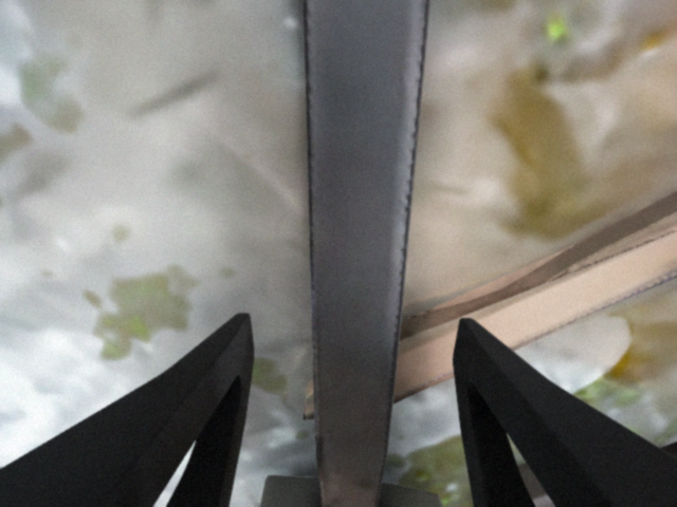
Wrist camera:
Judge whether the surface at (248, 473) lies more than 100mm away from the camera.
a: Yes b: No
a
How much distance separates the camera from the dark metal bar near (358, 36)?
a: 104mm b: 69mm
a
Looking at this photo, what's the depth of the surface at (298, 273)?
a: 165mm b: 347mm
a
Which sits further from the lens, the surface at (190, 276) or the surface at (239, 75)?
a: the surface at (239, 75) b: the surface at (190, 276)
b
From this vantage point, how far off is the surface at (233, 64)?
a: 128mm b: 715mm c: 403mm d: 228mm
a
